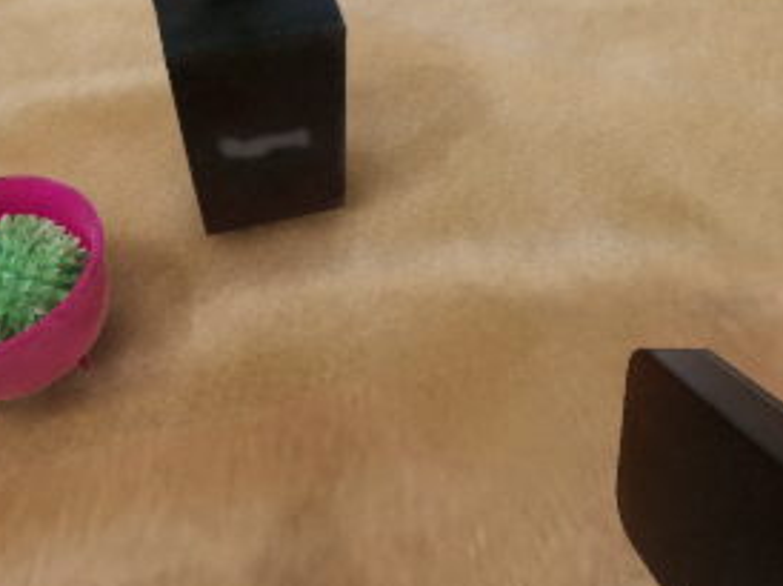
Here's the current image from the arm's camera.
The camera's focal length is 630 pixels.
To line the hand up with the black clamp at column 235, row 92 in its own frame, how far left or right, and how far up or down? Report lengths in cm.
Left by 1.3 cm / up by 3.3 cm
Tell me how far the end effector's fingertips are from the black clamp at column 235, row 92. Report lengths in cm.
9.9 cm
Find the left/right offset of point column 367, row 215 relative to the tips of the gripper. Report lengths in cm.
Right by 2.4 cm
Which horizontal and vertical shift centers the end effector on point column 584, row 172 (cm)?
Right by 10.1 cm / up by 0.4 cm
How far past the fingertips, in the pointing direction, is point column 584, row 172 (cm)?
14.5 cm
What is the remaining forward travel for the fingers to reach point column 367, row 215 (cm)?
13.1 cm
